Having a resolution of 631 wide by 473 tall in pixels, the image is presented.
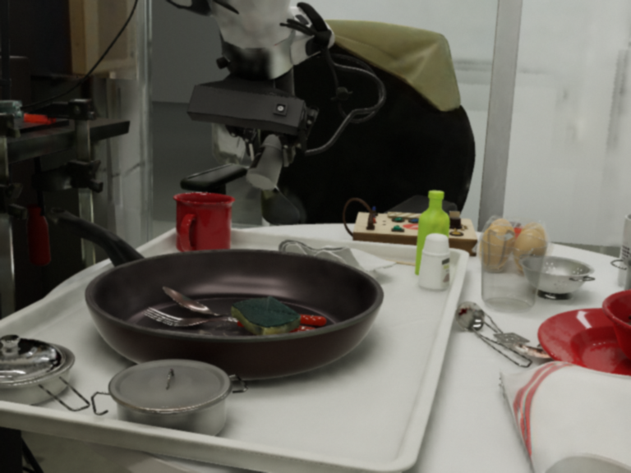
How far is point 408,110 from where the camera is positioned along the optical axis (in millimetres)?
2000

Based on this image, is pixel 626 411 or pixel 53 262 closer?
pixel 626 411

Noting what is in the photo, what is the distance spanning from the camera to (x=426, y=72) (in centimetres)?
198.6

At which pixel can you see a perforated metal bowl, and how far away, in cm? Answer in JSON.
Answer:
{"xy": [564, 268], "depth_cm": 109.3}

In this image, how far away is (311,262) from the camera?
3.206 feet

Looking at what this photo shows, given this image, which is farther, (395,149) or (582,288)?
(395,149)

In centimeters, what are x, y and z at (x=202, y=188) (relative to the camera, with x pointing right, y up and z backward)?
(-28.6, 12.2, -201.8)

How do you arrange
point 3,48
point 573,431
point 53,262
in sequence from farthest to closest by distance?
point 53,262 → point 3,48 → point 573,431

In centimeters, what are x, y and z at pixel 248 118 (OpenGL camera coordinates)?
(-7.5, 13.2, -89.5)

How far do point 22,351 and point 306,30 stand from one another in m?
0.469

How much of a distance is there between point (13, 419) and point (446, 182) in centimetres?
153.3

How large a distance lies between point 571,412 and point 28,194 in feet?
5.772

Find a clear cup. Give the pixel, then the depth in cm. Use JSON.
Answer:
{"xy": [518, 288], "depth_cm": 97.0}

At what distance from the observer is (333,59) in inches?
79.14

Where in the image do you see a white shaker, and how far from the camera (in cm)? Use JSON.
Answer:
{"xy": [439, 259], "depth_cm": 103.6}

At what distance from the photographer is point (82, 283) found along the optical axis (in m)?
0.954

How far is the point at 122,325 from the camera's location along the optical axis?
73.1 centimetres

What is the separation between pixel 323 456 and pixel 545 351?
0.320 metres

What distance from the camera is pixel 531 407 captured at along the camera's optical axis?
0.661 metres

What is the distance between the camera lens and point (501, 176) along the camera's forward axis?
2.230 metres
